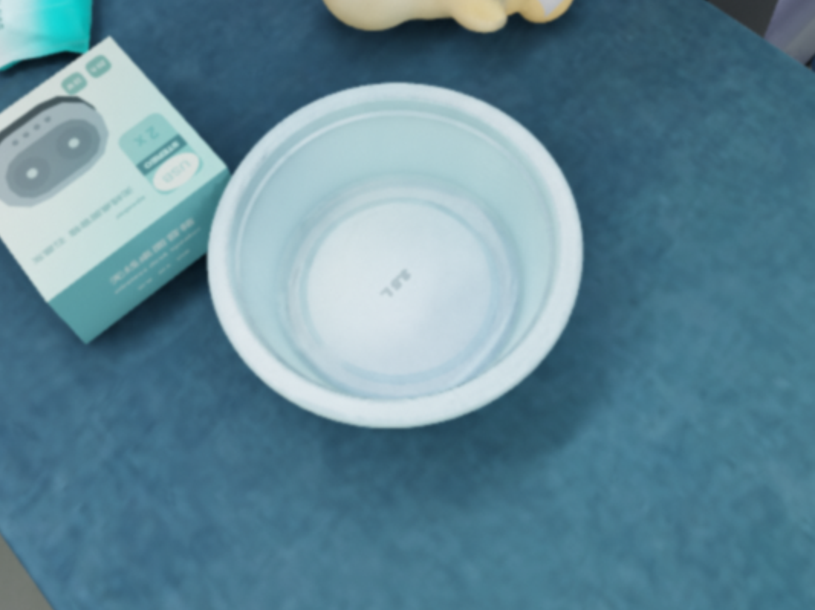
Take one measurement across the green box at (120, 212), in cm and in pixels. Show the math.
True size ≈ 18.4 cm
Opposite edges: (30, 93), (170, 279)
Size in pixels = √((170 − 30)² + (279 − 93)²) = 233 px
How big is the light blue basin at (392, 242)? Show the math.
True size ≈ 25.7 cm
Opposite edges: (207, 255), (582, 255)
Size in pixels = 582 − 207 = 375 px
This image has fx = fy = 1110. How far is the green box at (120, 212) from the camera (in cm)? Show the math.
Distance from the camera = focal length × true size / size in pixels = 1110 × 18.4 / 233 = 87.7 cm
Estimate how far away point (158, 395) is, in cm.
84.3
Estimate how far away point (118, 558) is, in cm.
79.1
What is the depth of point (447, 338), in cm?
82.4
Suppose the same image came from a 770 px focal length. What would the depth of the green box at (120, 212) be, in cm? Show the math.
Distance from the camera = focal length × true size / size in pixels = 770 × 18.4 / 233 = 60.8 cm
